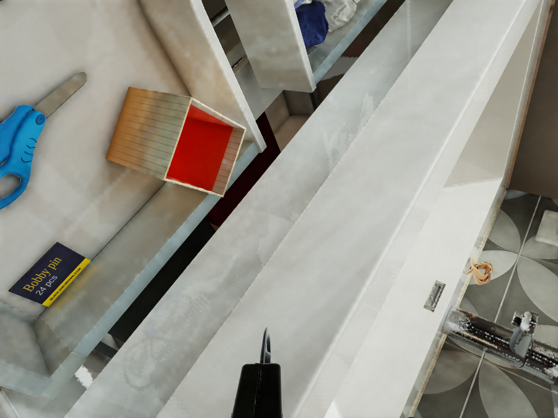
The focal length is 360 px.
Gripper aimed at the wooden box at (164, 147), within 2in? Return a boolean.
False
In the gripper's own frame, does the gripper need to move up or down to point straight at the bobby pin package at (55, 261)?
Down.
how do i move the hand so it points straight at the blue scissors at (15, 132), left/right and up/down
Left 7.5in, then up 3.5in.
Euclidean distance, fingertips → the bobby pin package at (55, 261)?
10.6in.
